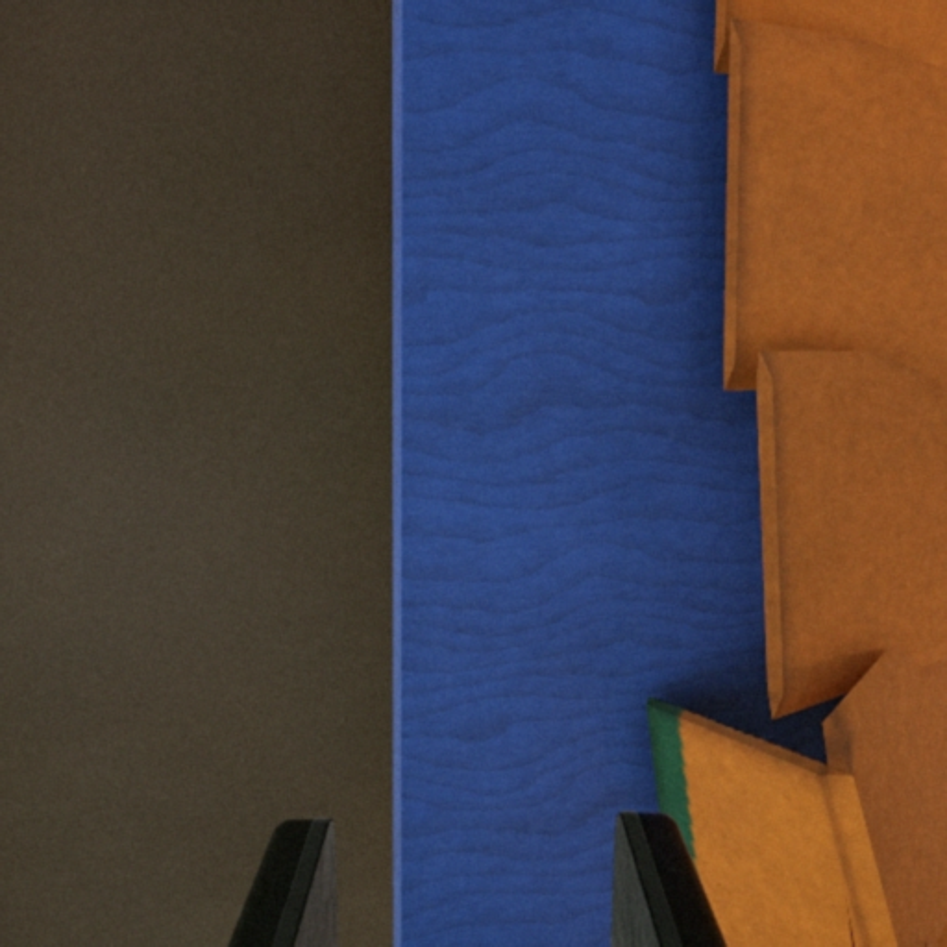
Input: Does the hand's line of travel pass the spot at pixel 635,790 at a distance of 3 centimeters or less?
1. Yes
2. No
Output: 2.
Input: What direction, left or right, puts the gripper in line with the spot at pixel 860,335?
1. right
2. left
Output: 1.
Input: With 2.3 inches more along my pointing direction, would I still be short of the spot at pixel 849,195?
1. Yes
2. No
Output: 1.
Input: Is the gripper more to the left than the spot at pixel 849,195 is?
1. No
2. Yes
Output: 2.
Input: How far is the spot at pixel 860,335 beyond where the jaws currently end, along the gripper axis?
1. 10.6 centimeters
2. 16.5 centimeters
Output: 1.
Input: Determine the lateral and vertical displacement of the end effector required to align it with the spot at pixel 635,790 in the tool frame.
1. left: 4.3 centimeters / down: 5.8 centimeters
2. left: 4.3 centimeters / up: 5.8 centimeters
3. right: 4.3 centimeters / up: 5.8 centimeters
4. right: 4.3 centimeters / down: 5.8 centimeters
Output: 4.
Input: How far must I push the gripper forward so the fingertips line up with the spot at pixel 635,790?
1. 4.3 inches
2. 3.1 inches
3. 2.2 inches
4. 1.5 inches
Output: 1.
